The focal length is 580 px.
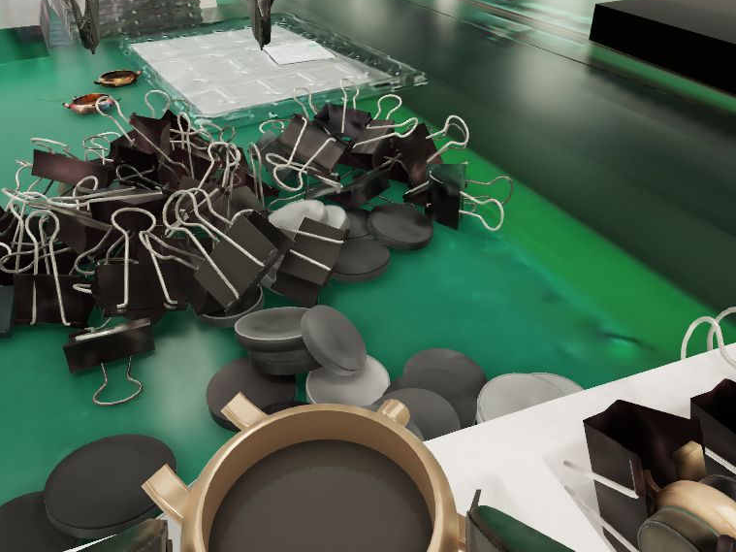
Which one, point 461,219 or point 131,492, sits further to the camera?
point 461,219

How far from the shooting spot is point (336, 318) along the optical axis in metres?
0.278

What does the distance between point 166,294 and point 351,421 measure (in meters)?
0.204

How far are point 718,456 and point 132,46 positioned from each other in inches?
30.34

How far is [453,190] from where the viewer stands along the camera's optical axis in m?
0.367

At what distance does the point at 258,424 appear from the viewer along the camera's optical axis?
100 millimetres

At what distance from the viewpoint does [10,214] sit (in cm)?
36.2

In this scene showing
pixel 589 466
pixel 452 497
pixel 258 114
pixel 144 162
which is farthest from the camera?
pixel 258 114

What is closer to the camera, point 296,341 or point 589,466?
point 589,466

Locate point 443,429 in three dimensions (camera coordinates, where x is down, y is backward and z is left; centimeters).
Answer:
(6.0, -23.4, -3.0)

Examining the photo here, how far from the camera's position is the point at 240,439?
9.8 cm

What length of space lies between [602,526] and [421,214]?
0.224 metres

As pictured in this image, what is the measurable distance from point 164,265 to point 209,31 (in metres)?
0.657

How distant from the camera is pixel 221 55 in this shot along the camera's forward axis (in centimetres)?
68.8

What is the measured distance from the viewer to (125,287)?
272mm

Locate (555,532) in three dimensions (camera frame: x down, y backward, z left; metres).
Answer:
(0.074, -0.176, -0.054)

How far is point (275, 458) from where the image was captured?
0.342 ft
